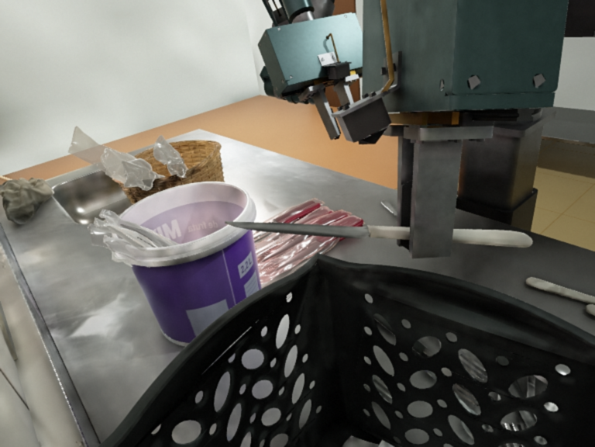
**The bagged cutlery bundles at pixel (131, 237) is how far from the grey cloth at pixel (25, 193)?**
Somewhere around 748 millimeters.

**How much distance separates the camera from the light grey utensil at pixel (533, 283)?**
That's 561 millimeters.

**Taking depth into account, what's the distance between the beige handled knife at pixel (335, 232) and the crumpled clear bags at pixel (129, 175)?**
About 589 millimeters, straight-line.

